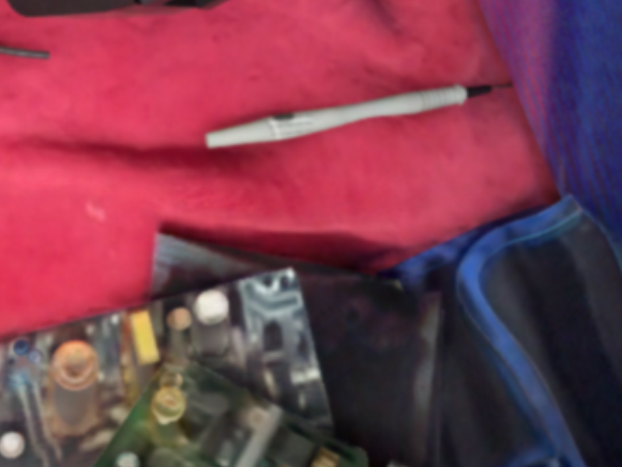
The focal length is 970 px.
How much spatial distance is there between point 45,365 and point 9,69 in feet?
0.39

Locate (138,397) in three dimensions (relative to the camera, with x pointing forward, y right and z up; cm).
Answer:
(36.8, -6.5, -6.2)

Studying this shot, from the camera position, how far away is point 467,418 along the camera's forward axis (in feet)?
1.31

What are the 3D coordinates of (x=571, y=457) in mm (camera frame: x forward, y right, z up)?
(394, 99, -86)

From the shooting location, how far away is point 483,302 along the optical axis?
0.40 metres

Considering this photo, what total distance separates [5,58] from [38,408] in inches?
5.42

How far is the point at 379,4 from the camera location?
1.392 ft

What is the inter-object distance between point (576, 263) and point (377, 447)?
108mm

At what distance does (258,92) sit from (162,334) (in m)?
0.11

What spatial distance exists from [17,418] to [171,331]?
0.07 m

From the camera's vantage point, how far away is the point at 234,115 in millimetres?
402

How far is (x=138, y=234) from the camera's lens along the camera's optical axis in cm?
38.3

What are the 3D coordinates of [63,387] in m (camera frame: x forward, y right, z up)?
(0.362, -0.093, -0.058)

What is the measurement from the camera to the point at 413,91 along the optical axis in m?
0.42

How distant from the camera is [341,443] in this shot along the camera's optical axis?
36.7 centimetres

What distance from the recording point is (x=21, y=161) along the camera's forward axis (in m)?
0.37

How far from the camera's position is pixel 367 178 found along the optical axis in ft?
1.34
